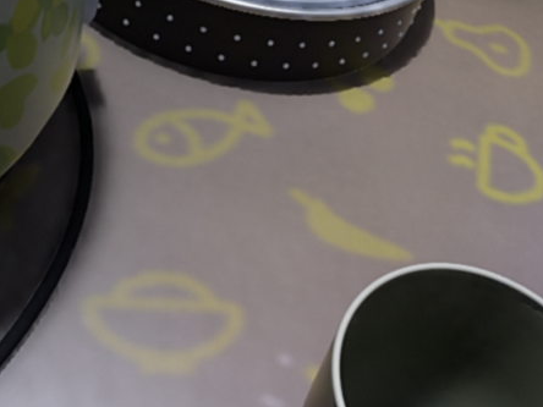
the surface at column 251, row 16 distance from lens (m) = 0.400
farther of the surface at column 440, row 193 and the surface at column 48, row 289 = surface at column 440, row 193
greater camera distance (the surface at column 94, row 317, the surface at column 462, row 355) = surface at column 94, row 317
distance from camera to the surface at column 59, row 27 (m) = 0.277
